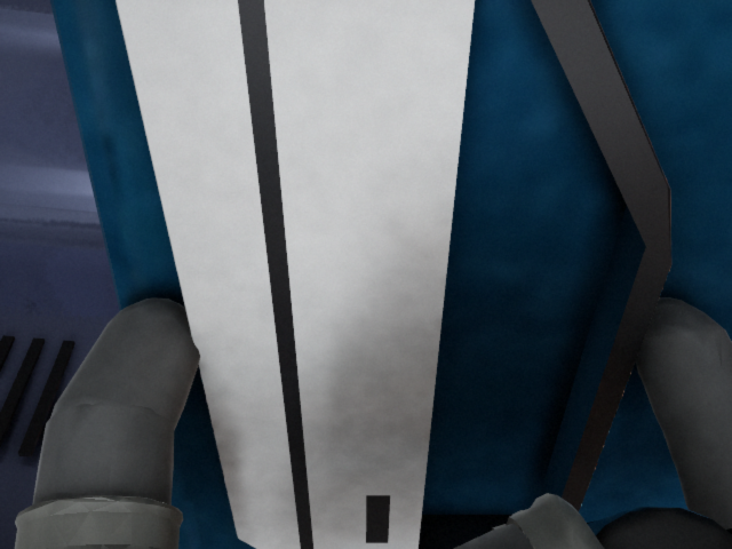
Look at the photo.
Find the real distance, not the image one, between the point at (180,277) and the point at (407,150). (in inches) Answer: 1.6 inches or so.
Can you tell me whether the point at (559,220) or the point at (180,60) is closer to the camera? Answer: Pretty sure it's the point at (180,60).
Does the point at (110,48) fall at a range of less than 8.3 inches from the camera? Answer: yes
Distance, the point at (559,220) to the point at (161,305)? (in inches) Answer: Around 2.6 inches.
